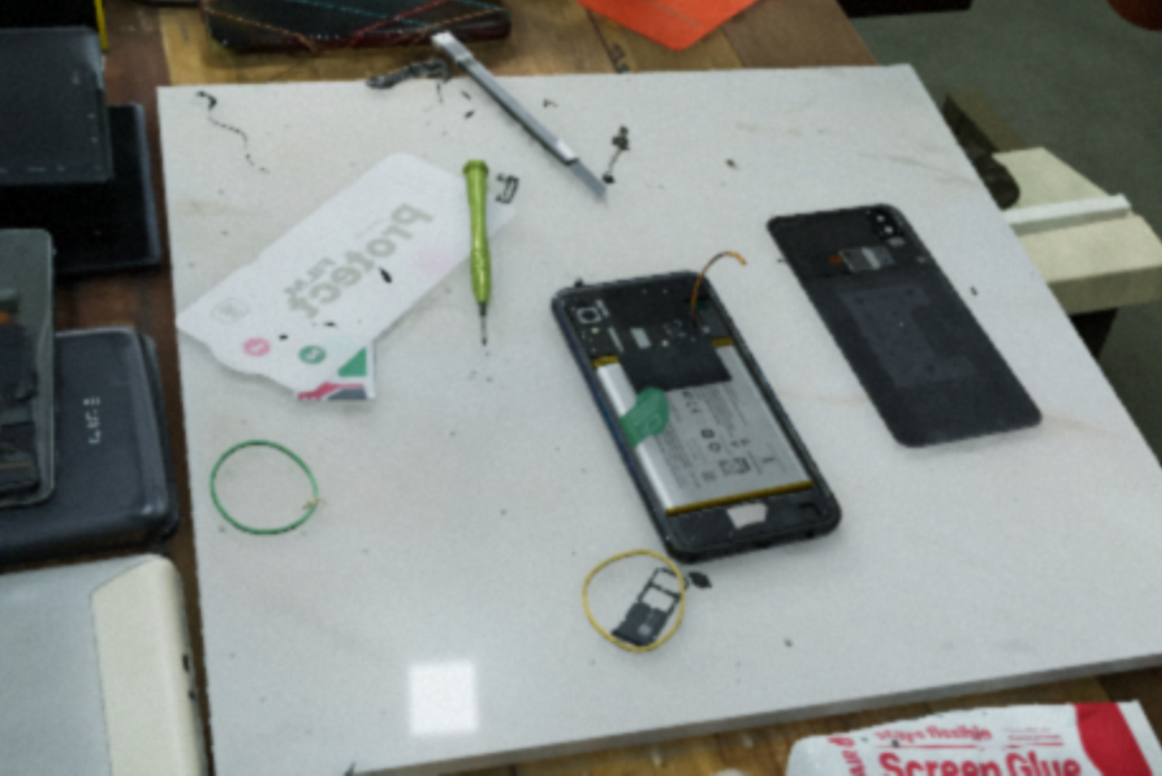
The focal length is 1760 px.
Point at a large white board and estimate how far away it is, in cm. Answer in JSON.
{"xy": [972, 566], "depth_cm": 71.1}
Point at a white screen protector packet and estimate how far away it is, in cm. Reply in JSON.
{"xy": [324, 260], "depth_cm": 79.0}
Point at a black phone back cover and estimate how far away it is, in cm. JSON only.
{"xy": [883, 260], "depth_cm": 85.2}
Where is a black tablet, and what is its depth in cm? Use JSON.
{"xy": [11, 131], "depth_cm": 80.1}
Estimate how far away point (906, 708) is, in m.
0.667
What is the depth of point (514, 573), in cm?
67.3
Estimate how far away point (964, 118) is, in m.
1.884
